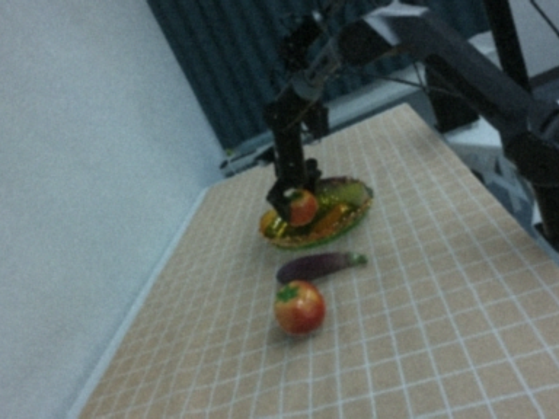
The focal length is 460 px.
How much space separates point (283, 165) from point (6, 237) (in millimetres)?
531

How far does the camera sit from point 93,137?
1.20 meters

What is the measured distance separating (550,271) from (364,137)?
0.90 meters

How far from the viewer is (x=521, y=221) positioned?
6.646ft

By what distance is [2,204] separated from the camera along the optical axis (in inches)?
32.65

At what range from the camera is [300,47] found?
1.14 meters

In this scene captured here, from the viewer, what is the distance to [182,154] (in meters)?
1.73

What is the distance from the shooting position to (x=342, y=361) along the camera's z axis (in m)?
0.62

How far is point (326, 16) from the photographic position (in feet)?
3.63

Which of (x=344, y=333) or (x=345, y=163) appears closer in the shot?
(x=344, y=333)

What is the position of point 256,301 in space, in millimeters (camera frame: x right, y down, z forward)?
(-42, 170, 848)

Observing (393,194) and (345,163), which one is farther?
(345,163)

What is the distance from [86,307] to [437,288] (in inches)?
27.03

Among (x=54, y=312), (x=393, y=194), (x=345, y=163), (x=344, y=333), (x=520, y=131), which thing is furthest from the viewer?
(x=345, y=163)

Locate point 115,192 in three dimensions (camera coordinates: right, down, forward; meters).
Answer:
(-0.433, -0.044, 1.203)

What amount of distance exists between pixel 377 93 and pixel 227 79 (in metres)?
0.68

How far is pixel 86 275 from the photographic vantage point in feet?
3.21
